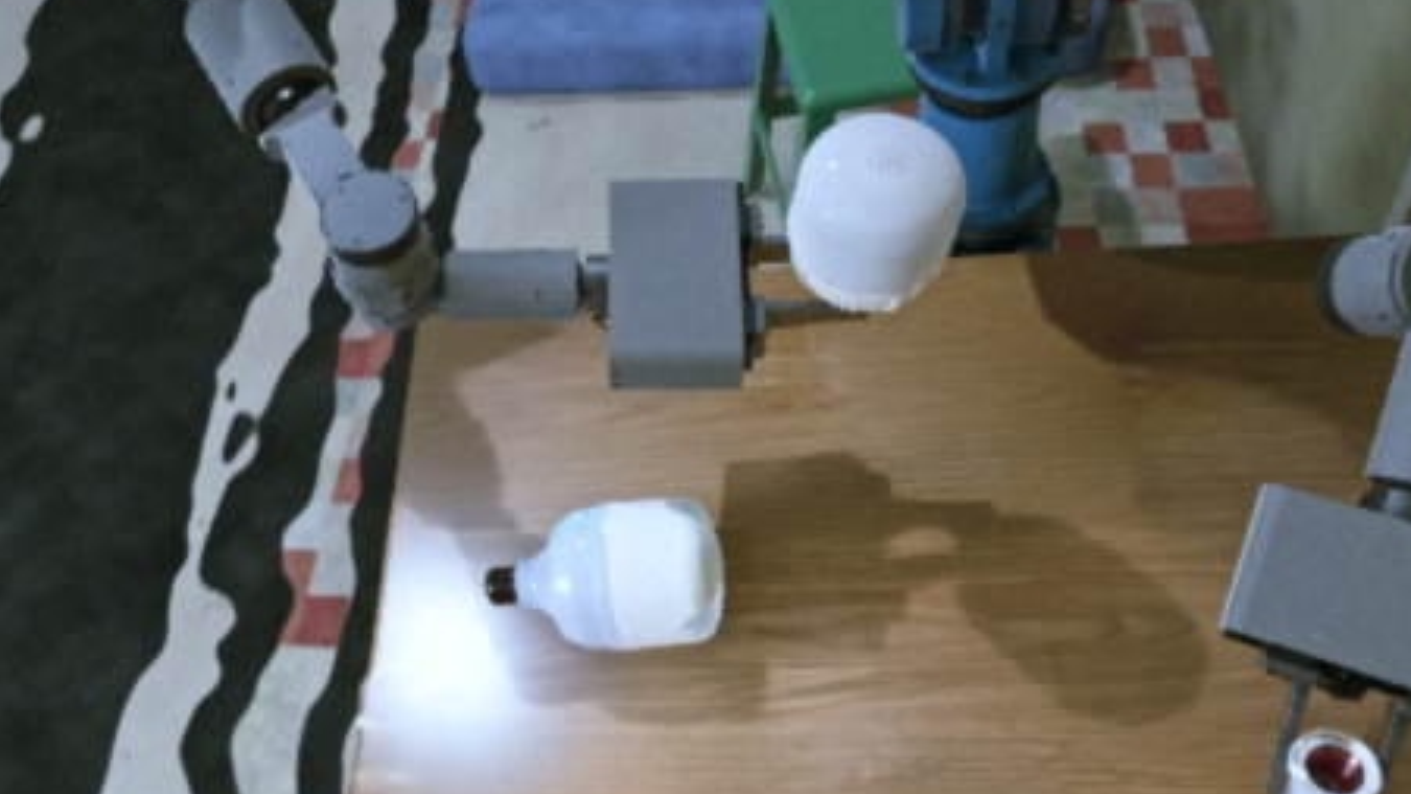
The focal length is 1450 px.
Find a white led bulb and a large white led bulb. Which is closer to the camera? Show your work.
White led bulb: pixel (672, 582), depth ≈ 89.9 cm
Large white led bulb: pixel (845, 199), depth ≈ 80.0 cm
Depths: 80.0 < 89.9
Answer: large white led bulb
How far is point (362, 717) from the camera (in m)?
0.970
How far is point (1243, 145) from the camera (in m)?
2.206
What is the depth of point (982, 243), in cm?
132.6
